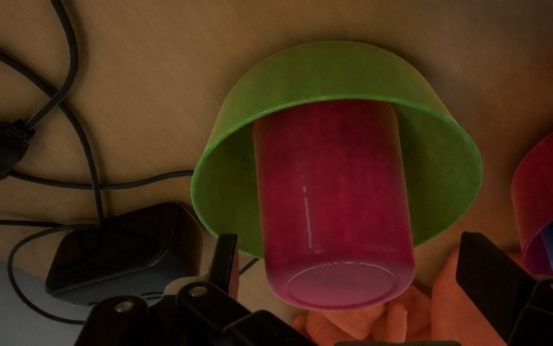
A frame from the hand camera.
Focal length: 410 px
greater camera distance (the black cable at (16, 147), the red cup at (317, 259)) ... black cable
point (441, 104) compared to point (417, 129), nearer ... point (441, 104)
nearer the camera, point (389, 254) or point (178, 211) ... point (389, 254)
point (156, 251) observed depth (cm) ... 23
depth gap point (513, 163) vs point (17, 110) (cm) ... 3
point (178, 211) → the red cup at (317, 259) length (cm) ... 13
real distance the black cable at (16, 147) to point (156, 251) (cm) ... 9
